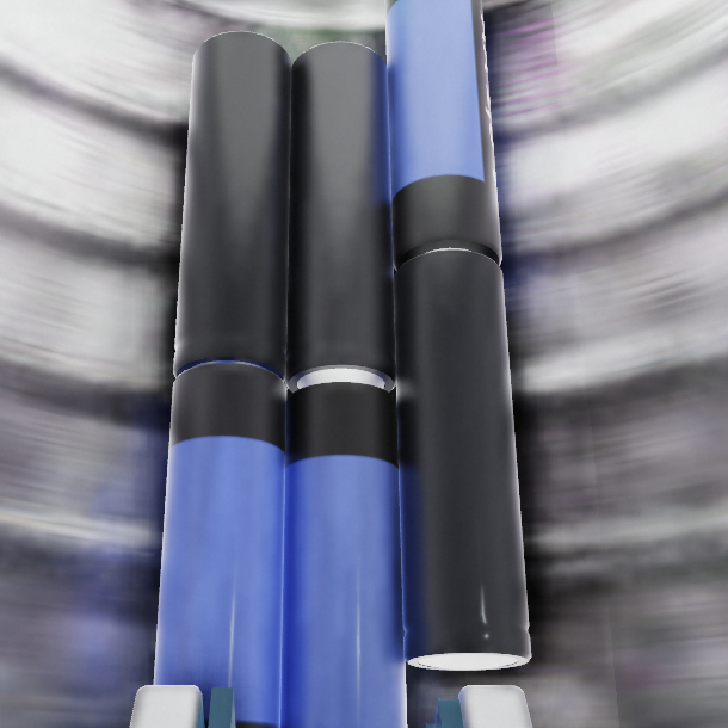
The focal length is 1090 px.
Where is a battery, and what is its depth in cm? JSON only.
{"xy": [324, 520], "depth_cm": 12.4}
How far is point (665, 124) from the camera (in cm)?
14.4
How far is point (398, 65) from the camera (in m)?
0.151
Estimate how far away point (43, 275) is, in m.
0.140
